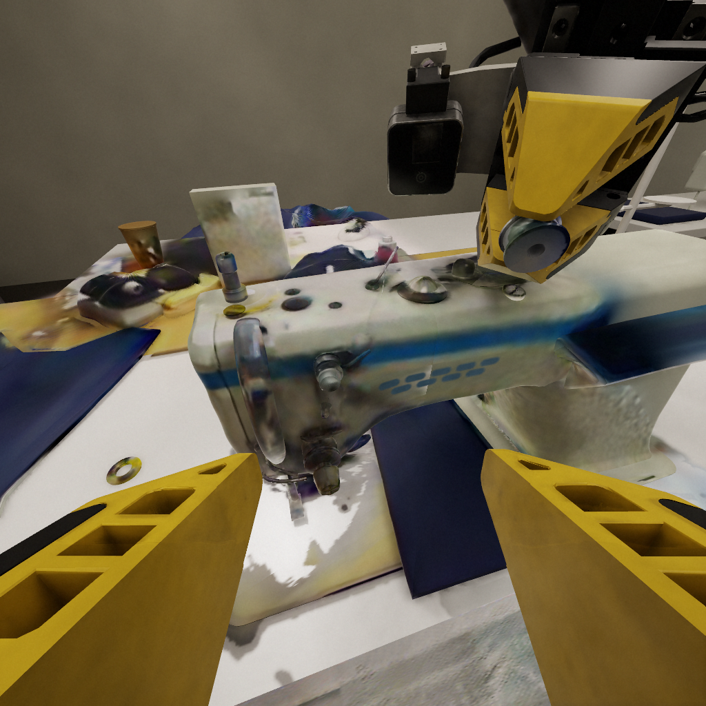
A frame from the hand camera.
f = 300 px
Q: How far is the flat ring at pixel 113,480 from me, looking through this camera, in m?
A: 0.352 meters, roughly.
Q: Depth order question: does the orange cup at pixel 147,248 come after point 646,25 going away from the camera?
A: yes
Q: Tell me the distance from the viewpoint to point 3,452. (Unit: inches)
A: About 15.1 inches from the camera.
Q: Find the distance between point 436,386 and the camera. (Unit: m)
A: Somewhere near 0.217 meters.
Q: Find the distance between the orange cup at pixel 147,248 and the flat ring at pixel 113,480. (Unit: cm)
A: Close to 73.1 centimeters.
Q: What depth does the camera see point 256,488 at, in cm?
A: Approximately 8.9 centimeters.
